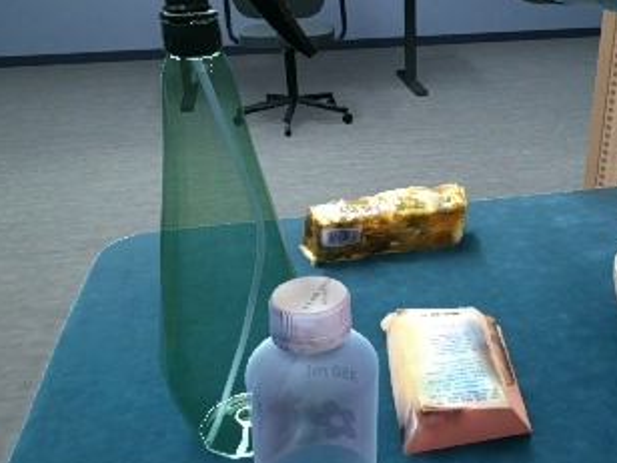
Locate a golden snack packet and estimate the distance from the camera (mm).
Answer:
(411,231), 654 mm

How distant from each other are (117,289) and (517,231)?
404mm

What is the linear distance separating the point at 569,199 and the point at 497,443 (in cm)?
43.4

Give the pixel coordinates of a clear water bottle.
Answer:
(291, 411)

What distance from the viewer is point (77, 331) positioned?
1.935 ft

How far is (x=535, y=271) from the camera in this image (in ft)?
2.02

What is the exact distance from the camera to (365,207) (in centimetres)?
66.9

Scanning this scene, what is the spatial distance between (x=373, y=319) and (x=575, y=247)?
0.790ft

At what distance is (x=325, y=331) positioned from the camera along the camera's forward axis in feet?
0.85

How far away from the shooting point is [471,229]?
710mm

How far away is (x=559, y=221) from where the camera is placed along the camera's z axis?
0.71 metres

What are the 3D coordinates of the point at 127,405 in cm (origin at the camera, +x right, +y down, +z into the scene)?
(-12.5, 12.4, 49.2)

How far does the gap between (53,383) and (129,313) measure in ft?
0.33

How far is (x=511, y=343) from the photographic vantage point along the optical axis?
51.4cm

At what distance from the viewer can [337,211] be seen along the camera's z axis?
2.182ft

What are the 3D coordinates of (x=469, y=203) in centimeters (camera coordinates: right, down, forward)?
(19.1, -3.3, 77.5)

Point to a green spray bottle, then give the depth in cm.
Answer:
(225, 233), 36.9 cm
